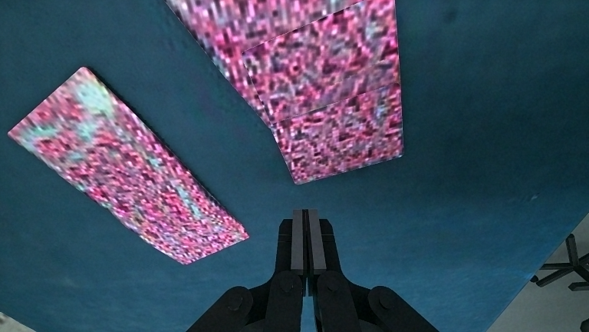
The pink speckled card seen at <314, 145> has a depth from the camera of 15.5 centimeters.
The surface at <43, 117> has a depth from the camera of 14.3 centimeters.
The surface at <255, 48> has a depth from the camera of 12.1 centimeters.
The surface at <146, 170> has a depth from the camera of 16.6 centimeters.
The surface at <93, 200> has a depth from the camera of 18.3 centimeters.
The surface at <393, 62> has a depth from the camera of 12.6 centimeters.
